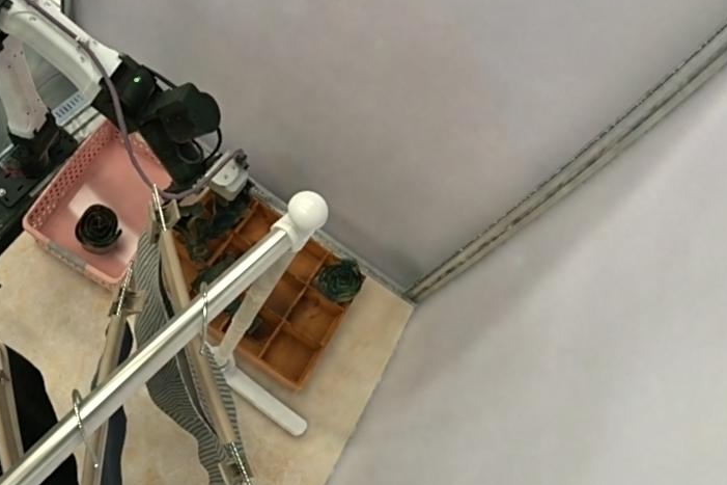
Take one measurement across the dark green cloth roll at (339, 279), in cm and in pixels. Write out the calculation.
Actual size ≈ 7.7 cm
Edges: (325, 267), (356, 294)
Size in pixels = √((356 - 325)² + (294 - 267)²) = 41 px
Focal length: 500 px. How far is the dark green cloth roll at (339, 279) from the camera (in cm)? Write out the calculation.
Depth = focal length × actual size / size in pixels = 500 × 7.7 / 41 = 93.9 cm
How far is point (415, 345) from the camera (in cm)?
88.3
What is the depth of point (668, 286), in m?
0.38
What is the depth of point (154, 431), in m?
0.68
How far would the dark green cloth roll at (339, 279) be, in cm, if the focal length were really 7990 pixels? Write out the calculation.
Depth = focal length × actual size / size in pixels = 7990 × 7.7 / 41 = 1500.6 cm
